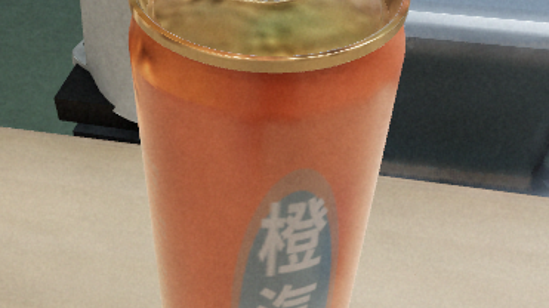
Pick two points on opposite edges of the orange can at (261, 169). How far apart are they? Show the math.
Actual size ≈ 5.1 cm
Endpoints: (143, 169), (378, 169)
Size in the image = 378 − 143 = 235 px
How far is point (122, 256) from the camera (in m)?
0.401
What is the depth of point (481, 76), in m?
0.577
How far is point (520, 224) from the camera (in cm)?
42.2
